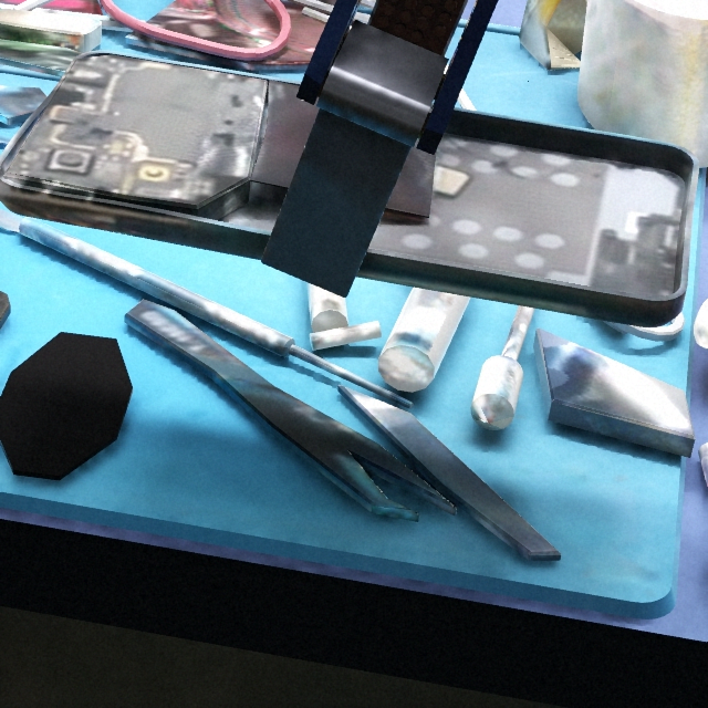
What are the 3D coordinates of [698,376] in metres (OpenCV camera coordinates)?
(0.101, 0.007, 0.606)

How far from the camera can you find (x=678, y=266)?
1.623 ft

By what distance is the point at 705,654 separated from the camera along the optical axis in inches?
20.34

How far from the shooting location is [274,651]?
0.54m

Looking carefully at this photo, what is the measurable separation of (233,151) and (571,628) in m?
0.15

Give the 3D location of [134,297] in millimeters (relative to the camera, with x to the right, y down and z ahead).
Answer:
(-65, -17, 608)

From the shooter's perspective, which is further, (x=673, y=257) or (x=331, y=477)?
(x=331, y=477)

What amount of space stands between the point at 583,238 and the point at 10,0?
325mm

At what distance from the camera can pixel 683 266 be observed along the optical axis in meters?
0.49

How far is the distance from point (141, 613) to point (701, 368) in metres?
0.18

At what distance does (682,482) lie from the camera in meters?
0.56

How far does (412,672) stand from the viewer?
53.4 cm

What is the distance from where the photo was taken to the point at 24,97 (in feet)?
2.28

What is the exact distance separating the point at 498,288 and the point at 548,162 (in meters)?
0.07

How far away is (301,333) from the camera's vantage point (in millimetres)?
600

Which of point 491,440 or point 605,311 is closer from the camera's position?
point 605,311

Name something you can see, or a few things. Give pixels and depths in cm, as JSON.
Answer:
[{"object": "tweezers", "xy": [437, 471], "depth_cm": 54.5}, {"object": "grey angular slab", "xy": [571, 376], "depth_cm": 57.7}]

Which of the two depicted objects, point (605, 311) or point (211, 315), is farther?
point (211, 315)
